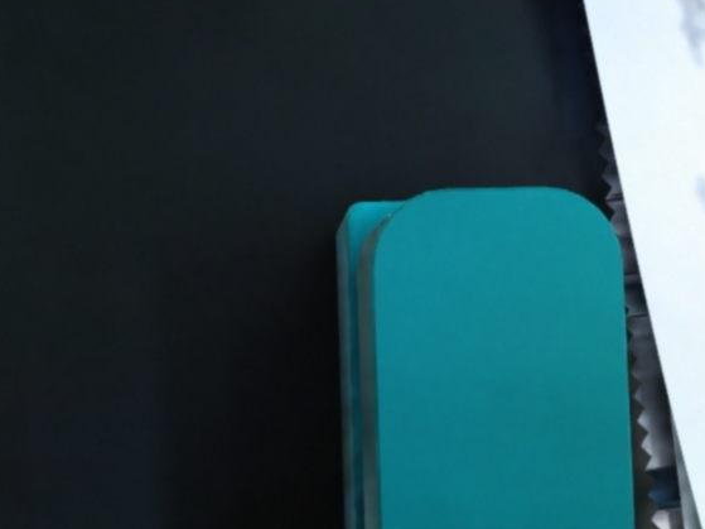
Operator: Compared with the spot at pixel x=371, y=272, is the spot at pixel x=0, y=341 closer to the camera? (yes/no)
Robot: no
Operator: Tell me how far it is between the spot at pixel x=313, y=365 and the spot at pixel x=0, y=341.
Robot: 2.2 in
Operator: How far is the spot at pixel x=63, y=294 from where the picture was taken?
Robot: 5.1 in
